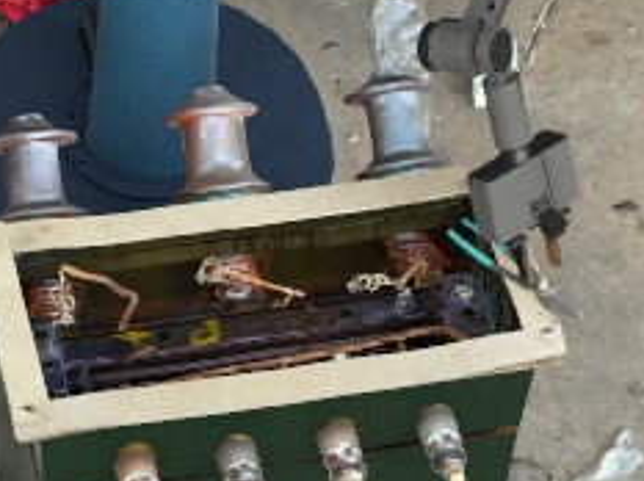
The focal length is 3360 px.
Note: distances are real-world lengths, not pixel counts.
The spot at (399,302) is how far from the spot at (521,341)? Reply in plain English. Answer: The segment joining the spot at (521,341) and the spot at (399,302) has a length of 0.23 meters.
Find the depth of the spot at (551,145). Reply in plain English. Answer: Seen from the camera, the spot at (551,145) lies at a depth of 4.02 meters.
What is the distance between the camera and the spot at (399,302)? Reply in plain English. Answer: The range from the camera to the spot at (399,302) is 4.21 meters.
The spot at (521,341) — depth? Reply in plain English. Answer: The depth of the spot at (521,341) is 4.03 meters.
i need the depth for the spot at (283,233)
Reply in plain English. Answer: The spot at (283,233) appears at a camera distance of 4.21 meters.
Estimate the distance between the camera and the spot at (59,410). Reply in plain English. Answer: Measured from the camera, the spot at (59,410) is 3.91 meters away.
